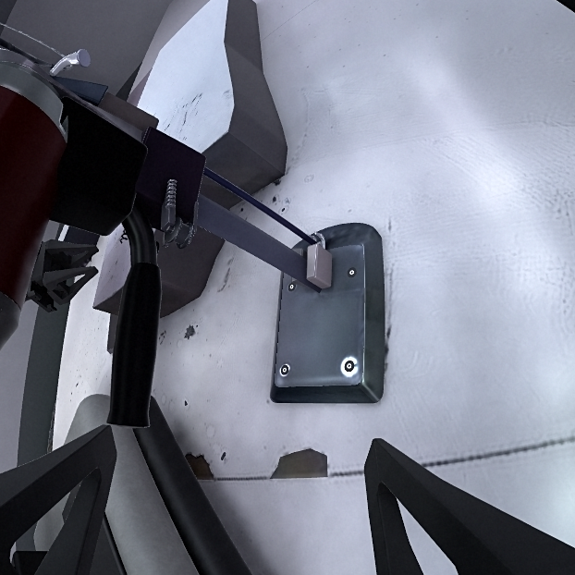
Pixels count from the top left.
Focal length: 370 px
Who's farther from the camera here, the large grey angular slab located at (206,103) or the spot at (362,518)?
the large grey angular slab located at (206,103)
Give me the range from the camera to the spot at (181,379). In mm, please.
668 mm
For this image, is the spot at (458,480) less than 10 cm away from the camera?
no
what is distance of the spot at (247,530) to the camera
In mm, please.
445 mm
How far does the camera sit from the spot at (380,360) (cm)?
41.9 cm
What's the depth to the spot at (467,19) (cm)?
50.8 cm
